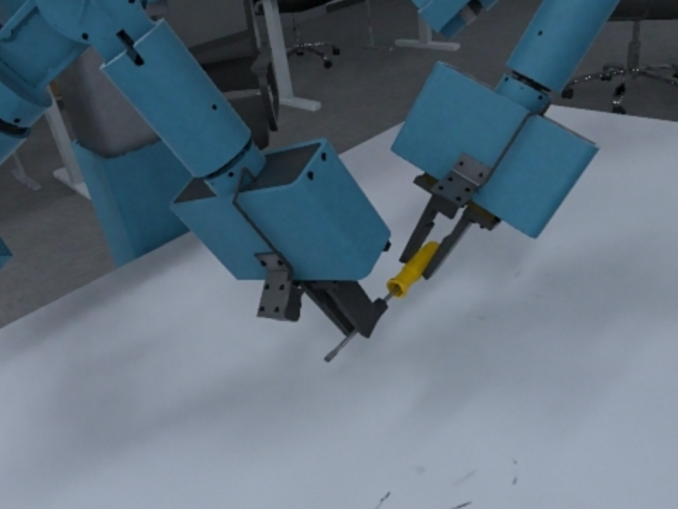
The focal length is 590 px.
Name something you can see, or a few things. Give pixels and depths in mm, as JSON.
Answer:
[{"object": "yellow screwdriver handle", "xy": [411, 273], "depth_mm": 522}]

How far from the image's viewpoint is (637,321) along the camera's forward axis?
1.812 ft

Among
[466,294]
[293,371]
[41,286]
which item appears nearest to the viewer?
[293,371]

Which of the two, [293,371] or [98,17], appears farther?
[293,371]

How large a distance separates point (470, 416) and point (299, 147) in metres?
0.262

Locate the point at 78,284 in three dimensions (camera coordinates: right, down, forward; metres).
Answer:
(-0.946, 0.110, 2.112)

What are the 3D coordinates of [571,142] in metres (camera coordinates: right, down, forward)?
(0.172, -0.084, 0.441)

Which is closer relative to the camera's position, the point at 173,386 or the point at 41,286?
the point at 173,386

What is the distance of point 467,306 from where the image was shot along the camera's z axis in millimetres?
602

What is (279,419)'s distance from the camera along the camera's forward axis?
50.7cm

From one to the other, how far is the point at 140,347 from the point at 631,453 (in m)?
0.453

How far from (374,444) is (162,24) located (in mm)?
341

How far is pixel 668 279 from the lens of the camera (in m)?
0.597

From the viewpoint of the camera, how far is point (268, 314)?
0.412 m

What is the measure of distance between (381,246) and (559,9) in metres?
0.221

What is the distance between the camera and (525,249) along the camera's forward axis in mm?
673

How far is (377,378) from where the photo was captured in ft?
1.748

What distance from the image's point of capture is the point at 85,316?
0.674 metres
